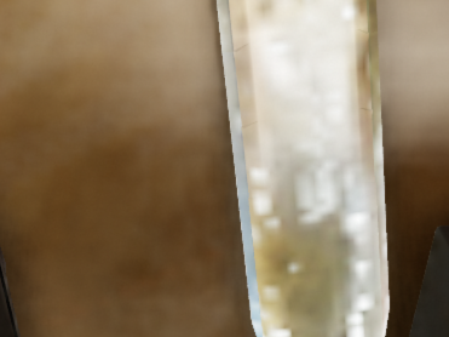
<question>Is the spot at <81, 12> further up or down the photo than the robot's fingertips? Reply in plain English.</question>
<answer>The spot at <81, 12> is further up in the photo.</answer>
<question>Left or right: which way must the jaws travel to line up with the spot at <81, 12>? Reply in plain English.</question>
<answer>Looks like left.</answer>
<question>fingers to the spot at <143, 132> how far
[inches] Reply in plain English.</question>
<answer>I'd put it at 0.8 in.</answer>
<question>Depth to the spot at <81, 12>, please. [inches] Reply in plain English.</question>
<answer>3.2 in, roughly.</answer>
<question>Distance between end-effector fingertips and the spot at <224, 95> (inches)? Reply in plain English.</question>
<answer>About 0.9 in straight-line.</answer>
